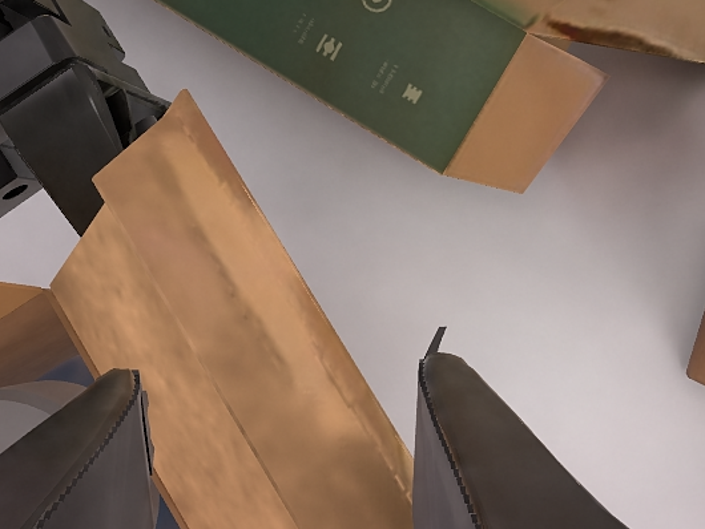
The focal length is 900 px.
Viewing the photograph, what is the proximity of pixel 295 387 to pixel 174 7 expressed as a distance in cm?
25.3

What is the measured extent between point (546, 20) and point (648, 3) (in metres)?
0.04

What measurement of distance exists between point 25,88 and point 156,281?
0.09 metres

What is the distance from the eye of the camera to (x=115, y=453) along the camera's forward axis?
0.07m

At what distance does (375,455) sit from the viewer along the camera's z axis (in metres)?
0.10

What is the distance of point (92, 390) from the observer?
81 millimetres

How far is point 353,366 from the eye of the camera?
101 mm

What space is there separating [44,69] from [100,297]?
4.9cm

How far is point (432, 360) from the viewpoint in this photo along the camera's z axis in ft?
0.28

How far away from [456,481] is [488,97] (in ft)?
0.86

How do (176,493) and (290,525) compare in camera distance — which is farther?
(176,493)

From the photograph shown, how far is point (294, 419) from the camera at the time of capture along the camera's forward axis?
0.311 feet

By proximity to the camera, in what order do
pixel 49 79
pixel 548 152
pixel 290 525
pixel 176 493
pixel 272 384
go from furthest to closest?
1. pixel 548 152
2. pixel 49 79
3. pixel 176 493
4. pixel 290 525
5. pixel 272 384

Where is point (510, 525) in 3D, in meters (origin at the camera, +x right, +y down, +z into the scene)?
(0.009, 0.016, 0.054)

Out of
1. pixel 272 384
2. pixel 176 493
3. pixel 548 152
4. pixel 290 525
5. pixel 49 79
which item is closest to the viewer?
pixel 272 384

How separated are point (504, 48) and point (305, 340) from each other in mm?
232

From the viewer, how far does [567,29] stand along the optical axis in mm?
311

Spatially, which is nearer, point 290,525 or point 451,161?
point 290,525

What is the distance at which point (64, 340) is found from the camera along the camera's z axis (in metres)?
0.19

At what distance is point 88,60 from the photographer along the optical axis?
0.17 meters

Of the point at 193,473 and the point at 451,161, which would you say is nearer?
the point at 193,473

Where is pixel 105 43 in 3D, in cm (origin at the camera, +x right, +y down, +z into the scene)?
(-5.5, -5.0, 20.1)

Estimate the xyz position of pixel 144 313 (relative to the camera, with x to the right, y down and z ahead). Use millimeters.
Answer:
(-30, 7, 129)
